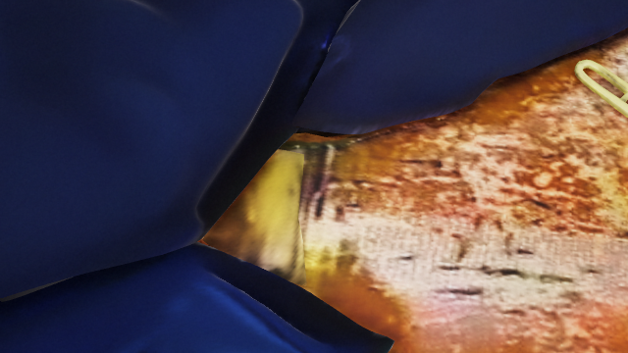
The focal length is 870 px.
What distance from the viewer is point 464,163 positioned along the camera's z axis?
1.892 feet

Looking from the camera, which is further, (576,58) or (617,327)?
(576,58)

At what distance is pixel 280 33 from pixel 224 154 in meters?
0.09

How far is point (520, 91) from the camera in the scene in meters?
0.61

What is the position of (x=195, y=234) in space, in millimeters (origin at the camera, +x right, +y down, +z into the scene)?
(-70, 34, 510)

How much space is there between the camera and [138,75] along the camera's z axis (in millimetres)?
496

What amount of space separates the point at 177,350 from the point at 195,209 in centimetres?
8.8

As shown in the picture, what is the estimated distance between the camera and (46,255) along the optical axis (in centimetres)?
44.5

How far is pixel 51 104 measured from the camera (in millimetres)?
479

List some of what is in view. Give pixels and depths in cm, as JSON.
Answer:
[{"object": "yellow handled thread snips", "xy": [580, 75], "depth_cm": 60.9}]

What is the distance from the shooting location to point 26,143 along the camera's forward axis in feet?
1.50

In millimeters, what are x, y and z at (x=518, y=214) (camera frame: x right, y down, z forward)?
(132, 24, 558)

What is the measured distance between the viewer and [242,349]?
0.47 m

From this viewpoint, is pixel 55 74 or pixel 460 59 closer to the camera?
pixel 55 74

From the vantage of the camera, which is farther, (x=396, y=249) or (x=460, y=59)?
(x=460, y=59)

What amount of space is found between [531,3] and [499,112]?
8.7 centimetres

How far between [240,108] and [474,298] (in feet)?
0.60

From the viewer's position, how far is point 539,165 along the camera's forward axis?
57.7 centimetres
